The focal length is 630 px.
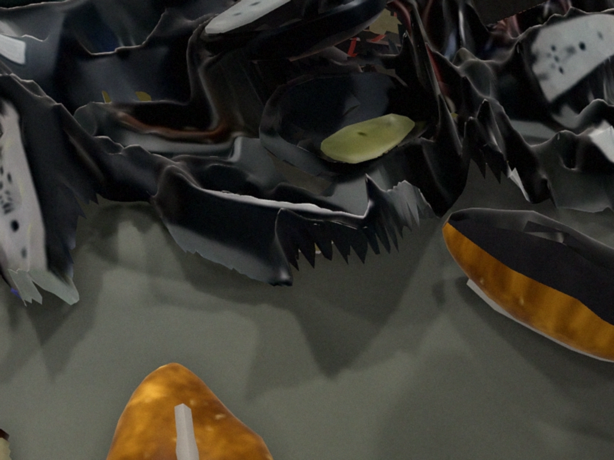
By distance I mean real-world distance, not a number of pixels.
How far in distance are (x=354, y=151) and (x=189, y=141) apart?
0.069 metres

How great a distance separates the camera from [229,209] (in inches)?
7.76

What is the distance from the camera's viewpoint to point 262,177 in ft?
0.805

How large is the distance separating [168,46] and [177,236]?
0.323ft

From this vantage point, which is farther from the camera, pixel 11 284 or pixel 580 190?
pixel 580 190

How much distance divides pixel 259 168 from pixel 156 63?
65 mm

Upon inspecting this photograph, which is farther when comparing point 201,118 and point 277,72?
point 201,118

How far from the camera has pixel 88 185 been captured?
205 millimetres

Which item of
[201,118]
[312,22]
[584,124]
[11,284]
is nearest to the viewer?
[11,284]

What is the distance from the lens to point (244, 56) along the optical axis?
0.224 m

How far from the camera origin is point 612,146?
0.868 ft

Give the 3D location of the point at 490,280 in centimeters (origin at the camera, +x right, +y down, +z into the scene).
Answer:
(6.0, 1.6, 20.5)

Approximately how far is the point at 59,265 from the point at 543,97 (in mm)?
255

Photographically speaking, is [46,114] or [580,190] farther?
[580,190]

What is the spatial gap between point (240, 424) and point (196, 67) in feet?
0.471

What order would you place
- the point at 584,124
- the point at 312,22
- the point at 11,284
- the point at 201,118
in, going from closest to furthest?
1. the point at 11,284
2. the point at 312,22
3. the point at 201,118
4. the point at 584,124

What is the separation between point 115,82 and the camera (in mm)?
258

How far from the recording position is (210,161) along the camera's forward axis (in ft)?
0.788

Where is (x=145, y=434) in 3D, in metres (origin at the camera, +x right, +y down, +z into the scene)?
(-0.033, 0.042, 0.129)

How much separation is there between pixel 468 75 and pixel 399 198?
113 millimetres

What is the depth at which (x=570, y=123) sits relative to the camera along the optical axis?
33.0 centimetres

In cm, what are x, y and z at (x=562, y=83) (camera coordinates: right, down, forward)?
(13.1, -7.6, 32.5)

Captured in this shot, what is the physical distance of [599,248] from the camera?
0.198m
